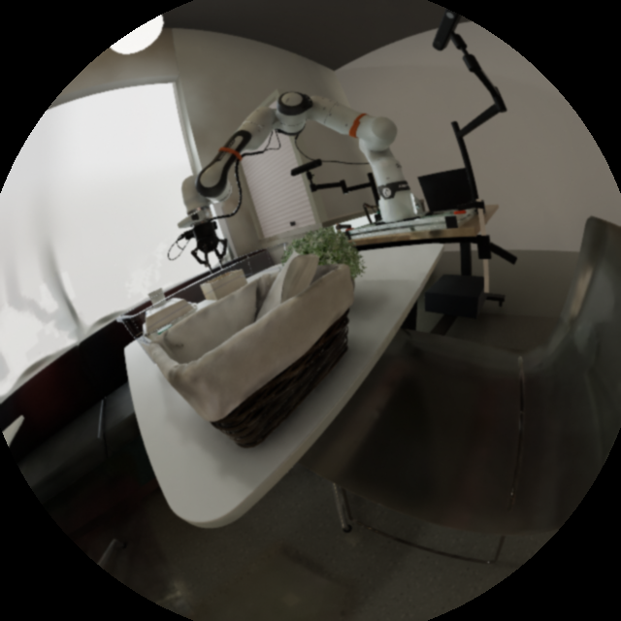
Prompt: Check if the lined dark basket at (232, 395) is closer to camera than the point at (491, 480).
Response: yes

Prompt: From the point at (312, 448), how far is the lined dark basket at (232, 395) (cm)?
Response: approximately 36.9 cm

Prompt: Distance of the point at (312, 448) from camera < 20 cm?
Response: no

Prompt: Work out how far the point at (491, 480) is from the point at (428, 435). Measure in cm.
Response: approximately 17.2 cm

Prompt: How far from the camera would you say the point at (374, 370) is (cm)?
Response: approximately 58.5 cm

Prompt: Quick one: the point at (192, 477) or the point at (428, 435), which is farther out from the camera?
Response: the point at (428, 435)

Prompt: Of the point at (430, 474) and the point at (192, 403), is the latter farther from the camera?
Response: no

Prompt: How far from the point at (192, 477) is the point at (430, 474) (cm)?
Response: approximately 39.0 cm

